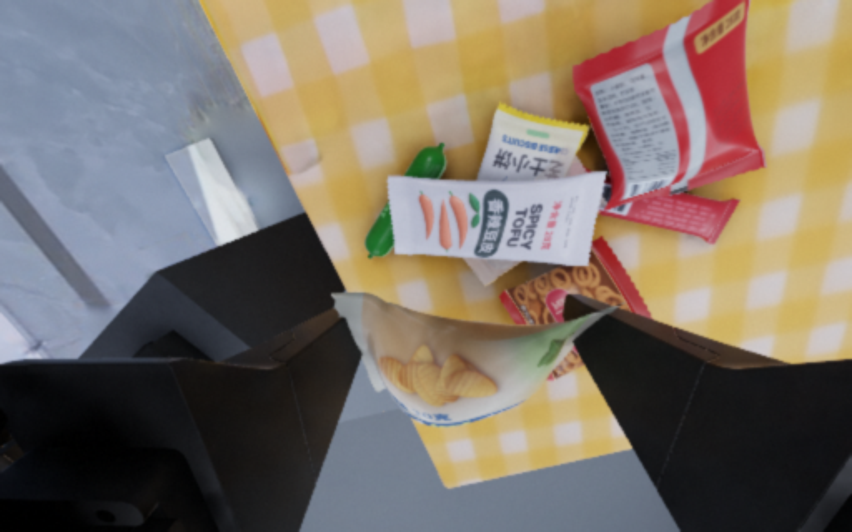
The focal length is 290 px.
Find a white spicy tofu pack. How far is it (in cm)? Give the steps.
Pixel: (420, 211)
Edge pixels: (391, 218), (595, 218)
Size in the image = 595 − 391 = 204 px
Physical size ≈ 12.9 cm
Depth = focal length × physical size / size in the image = 290 × 12.9 / 204 = 18.3 cm
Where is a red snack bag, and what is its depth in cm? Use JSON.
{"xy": [678, 142], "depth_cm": 16.3}
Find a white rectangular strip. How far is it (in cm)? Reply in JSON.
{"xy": [217, 197], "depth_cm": 60.1}
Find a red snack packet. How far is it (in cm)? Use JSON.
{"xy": [696, 218], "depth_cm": 19.8}
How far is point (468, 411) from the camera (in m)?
0.106
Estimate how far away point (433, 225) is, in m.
0.192
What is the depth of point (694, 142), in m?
0.162
